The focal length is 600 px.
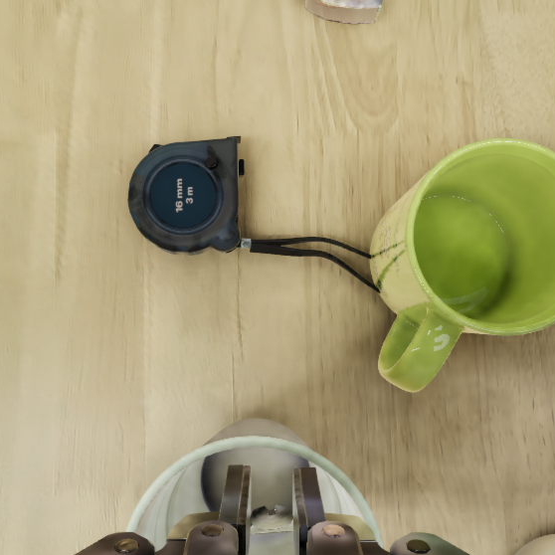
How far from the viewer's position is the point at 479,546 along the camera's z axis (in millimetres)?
339

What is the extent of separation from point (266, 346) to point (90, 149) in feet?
0.51

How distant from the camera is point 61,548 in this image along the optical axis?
33.3 cm

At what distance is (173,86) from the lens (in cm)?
35.5

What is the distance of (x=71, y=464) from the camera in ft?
1.10

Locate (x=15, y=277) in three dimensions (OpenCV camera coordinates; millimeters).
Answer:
(-152, 0, 344)

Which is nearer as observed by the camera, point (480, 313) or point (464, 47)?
point (480, 313)

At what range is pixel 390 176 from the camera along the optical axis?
1.162ft

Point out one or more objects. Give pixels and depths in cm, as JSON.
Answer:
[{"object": "tape measure", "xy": [204, 218], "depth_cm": 31.6}, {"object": "green cup", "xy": [445, 239], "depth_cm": 34.0}, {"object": "tape dispenser", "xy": [343, 5], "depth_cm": 34.2}]

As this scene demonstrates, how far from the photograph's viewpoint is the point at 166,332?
1.128 ft

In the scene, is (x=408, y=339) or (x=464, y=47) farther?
(x=464, y=47)

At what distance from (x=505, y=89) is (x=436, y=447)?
8.49 inches

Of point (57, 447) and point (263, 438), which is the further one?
point (57, 447)

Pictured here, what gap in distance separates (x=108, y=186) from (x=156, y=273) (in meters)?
0.06

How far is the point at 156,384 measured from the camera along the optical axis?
1.120 ft

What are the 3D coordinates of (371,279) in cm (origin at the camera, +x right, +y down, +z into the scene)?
(5.5, 0.1, 34.9)

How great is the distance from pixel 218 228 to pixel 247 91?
0.10 m

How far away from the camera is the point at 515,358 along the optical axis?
0.35 m
